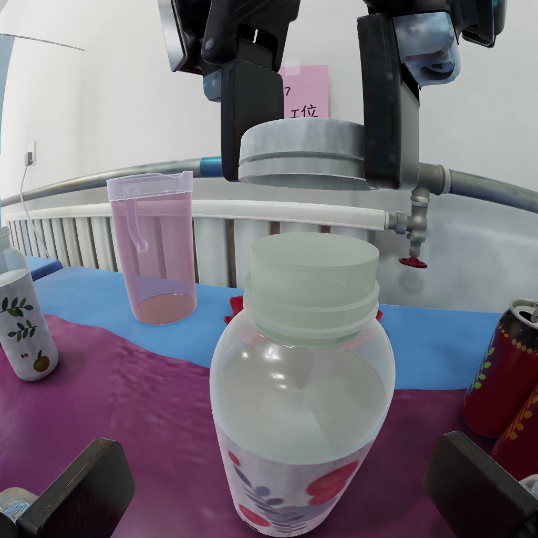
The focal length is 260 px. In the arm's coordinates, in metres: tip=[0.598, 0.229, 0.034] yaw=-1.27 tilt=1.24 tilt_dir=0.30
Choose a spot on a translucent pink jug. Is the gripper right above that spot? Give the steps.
Translucent pink jug: at (152, 209)
Going straight down, the gripper lands at: (276, 531)
Offset right in the picture: about -0.142 m
Offset up in the picture: about 0.251 m
Picture right, in the arm's axes = (cos(yaw), sin(yaw)) = (cos(-1.27), sin(-1.27)) = (0.296, -0.955)
Picture up, in the arm's axes = (-sin(yaw), cos(yaw)) = (0.955, 0.296)
Move = offset right * picture right + offset up * picture up = -0.142 * (0.296, -0.955) + 0.251 * (0.955, 0.296) = (0.198, 0.210) m
Goal = tip + move = (0.598, 0.229) + (0.198, 0.210) = (0.796, 0.439) m
Length of the move = sqrt(0.198^2 + 0.210^2) = 0.289 m
Lined up (within 0.02 m)? 0.289 >= 0.02, so no
